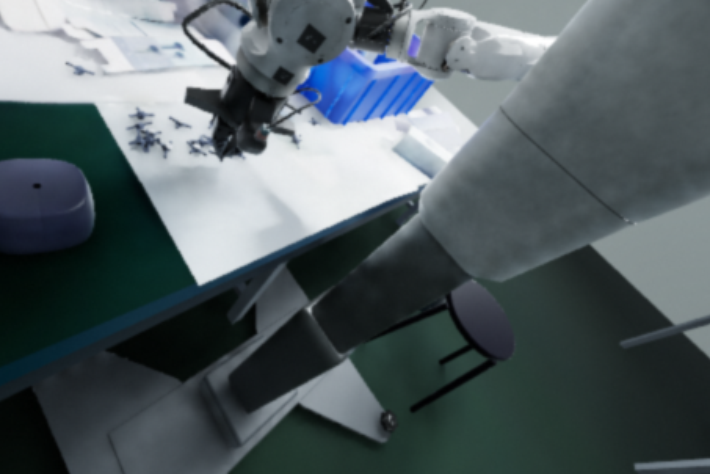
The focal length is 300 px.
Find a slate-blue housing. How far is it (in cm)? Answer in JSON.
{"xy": [25, 215], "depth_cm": 27.1}
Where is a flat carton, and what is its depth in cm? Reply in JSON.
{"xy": [188, 54], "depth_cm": 63.4}
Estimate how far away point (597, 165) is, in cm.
22.7
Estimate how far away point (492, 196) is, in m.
0.285
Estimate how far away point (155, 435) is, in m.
0.774
